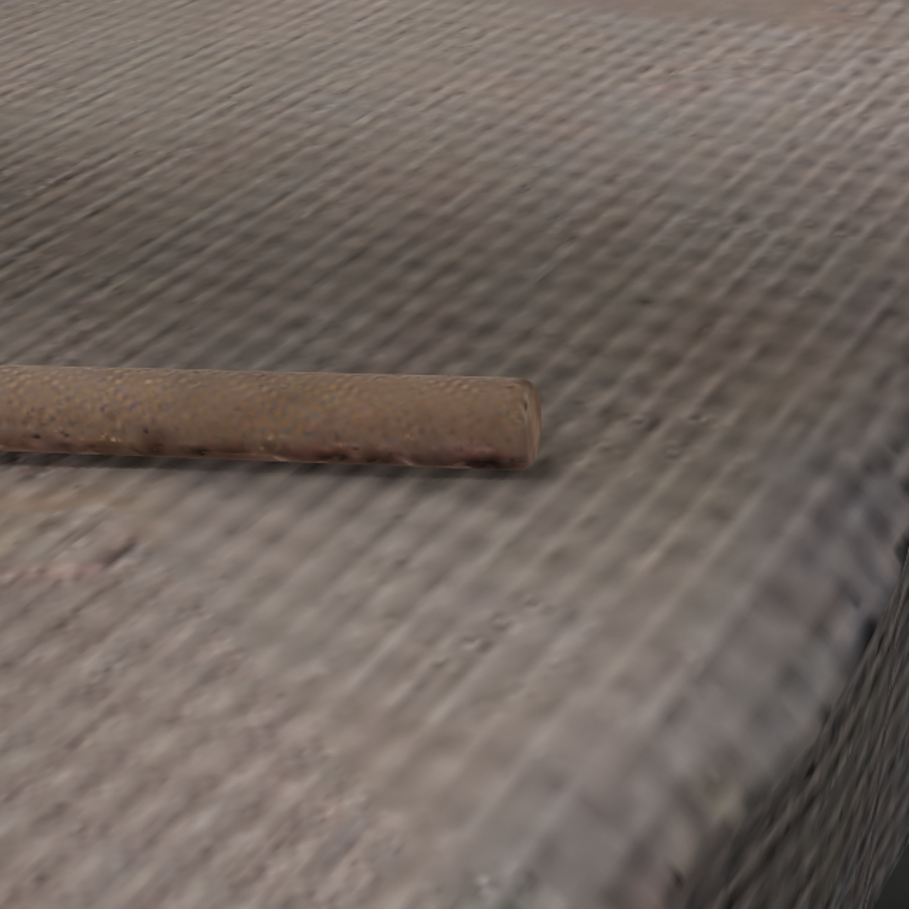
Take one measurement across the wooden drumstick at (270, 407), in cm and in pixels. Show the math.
Physical span ~ 1.5 cm
Opposite edges: (269, 461), (271, 372)
Apparent span = sqrt((271 - 269)**2 + (461 - 372)**2) = 89 px
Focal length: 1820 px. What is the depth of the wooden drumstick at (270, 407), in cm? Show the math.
Distance from the camera = focal length * physical span / apparent span = 1820 * 1.5 / 89 = 30.7 cm
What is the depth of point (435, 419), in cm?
30.1
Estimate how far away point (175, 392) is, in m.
0.314
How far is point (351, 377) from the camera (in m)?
0.310
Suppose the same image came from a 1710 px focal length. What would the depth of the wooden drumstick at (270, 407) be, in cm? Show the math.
Distance from the camera = focal length * physical span / apparent span = 1710 * 1.5 / 89 = 28.8 cm
